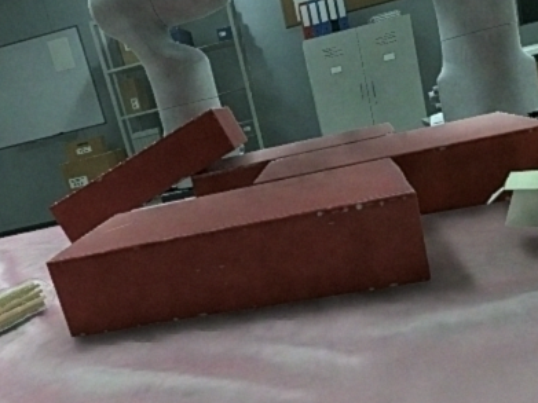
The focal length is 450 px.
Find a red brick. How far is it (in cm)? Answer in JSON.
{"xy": [229, 231], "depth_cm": 26.5}
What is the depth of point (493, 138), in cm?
34.4
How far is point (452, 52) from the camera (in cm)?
70.7
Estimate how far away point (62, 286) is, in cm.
28.8
